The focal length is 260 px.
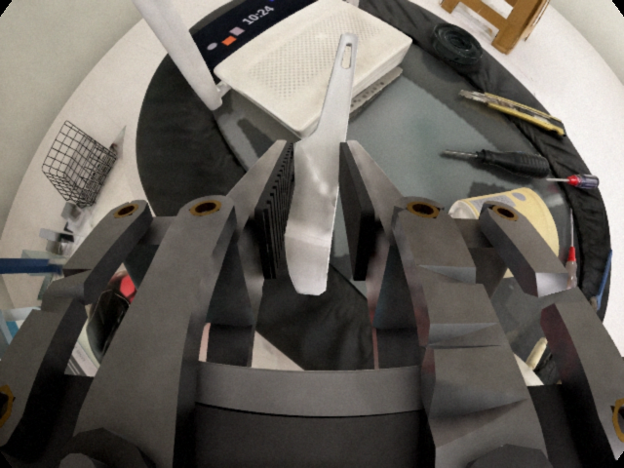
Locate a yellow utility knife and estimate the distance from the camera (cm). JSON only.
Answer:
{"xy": [534, 114], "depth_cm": 19.0}

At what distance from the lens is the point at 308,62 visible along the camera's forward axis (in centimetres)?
17.9

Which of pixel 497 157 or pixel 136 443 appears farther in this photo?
pixel 497 157

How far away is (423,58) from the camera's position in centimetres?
21.4

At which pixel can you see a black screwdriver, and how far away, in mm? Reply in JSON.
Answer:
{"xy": [526, 170], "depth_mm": 179}

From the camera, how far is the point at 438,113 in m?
0.21

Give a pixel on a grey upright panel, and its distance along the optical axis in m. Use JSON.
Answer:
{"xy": [63, 236], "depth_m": 0.526}

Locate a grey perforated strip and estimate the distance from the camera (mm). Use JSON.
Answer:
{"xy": [363, 98], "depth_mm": 197}

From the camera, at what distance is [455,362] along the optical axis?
1.9 centimetres

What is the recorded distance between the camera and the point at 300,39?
183 millimetres

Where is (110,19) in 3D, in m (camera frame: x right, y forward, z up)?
(-0.862, 0.604, 0.920)

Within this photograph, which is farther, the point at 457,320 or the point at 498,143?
the point at 498,143

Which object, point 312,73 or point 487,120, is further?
point 487,120

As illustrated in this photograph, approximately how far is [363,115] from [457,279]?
20.8cm

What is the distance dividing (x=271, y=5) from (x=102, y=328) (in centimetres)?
54.2

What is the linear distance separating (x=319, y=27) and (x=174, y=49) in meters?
0.13

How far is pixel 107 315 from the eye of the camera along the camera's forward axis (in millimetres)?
346

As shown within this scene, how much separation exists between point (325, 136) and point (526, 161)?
20.0 centimetres

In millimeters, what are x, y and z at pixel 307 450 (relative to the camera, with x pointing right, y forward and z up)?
(0, 17, -18)

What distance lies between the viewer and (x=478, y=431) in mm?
13

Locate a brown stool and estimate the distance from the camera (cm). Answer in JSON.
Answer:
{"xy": [508, 30], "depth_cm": 56.4}

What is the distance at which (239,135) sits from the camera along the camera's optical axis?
0.21m

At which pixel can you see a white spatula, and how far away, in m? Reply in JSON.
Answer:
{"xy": [312, 174], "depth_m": 0.117}
